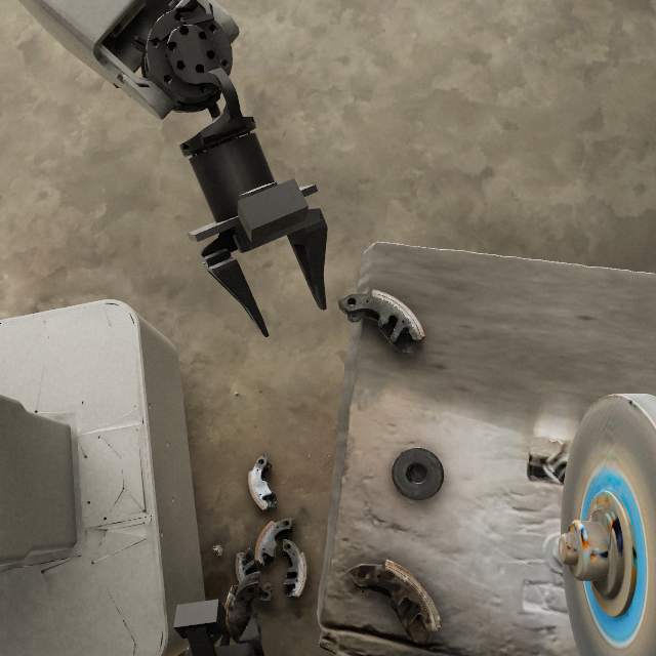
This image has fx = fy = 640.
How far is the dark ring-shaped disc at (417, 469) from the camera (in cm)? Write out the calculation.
Real size ~ 4.6 cm
Edges: (417, 446), (417, 499)
Size in the image = 499 - 446 = 53 px
Distance from the camera = focal length * real size / size in the image = 640 * 4.6 / 53 = 55.5 cm
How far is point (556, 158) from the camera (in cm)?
119.7
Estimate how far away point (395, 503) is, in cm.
58.0
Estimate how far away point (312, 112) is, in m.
1.265
